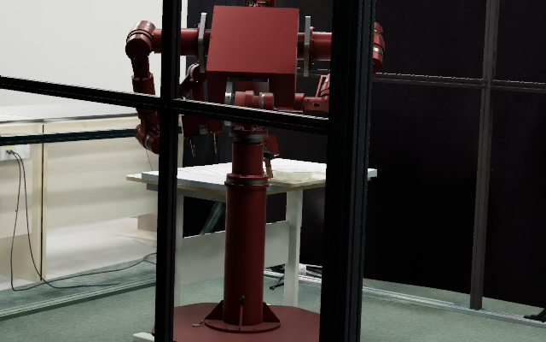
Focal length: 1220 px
**Find the distance between pixel (494, 187) and the camera. Reply in plain English.**
The depth at pixel (494, 187) is 5.53 metres.

**Could you check if pixel (316, 51) is closer to the camera than 8 metres? (Y/N)**
Y

**How far does pixel (231, 1) lie from the point of view of this shot? Reply in plain English.**
Along the camera's viewing axis, pixel (231, 1) is 5.88 metres out.

**How far from the camera would you say pixel (31, 309) is? Reply in plain English.**
In camera coordinates, pixel (31, 309) has a depth of 4.99 metres.

**From this vantage point, how far off is pixel (404, 38)? Reply in plain English.**
Measured from the camera, pixel (404, 38) is 5.71 metres away.

